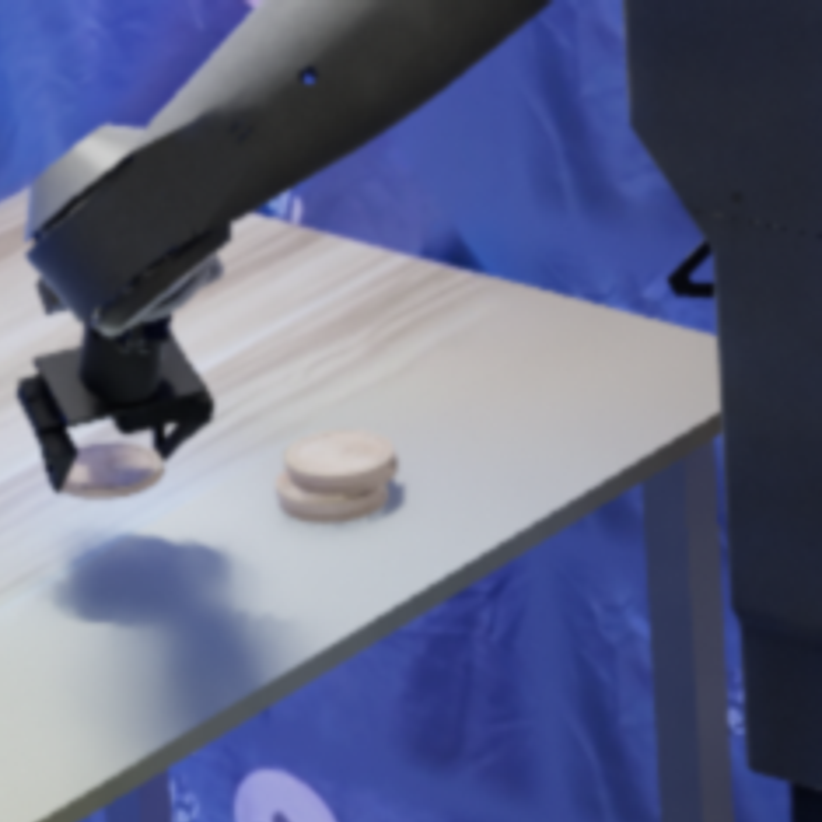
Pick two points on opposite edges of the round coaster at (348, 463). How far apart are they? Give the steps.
Actual span ≈ 8.0 cm
Edges: (283, 458), (394, 458)
Apparent span = 394 − 283 = 111 px
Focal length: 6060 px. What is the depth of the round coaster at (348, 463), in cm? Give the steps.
Depth = focal length × actual span ÷ apparent span = 6060 × 8.0 ÷ 111 = 436.8 cm
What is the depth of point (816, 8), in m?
3.793
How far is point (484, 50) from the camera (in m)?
3.615
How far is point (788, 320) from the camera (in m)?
3.906
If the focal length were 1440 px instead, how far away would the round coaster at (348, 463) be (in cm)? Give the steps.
Depth = focal length × actual span ÷ apparent span = 1440 × 8.0 ÷ 111 = 103.8 cm
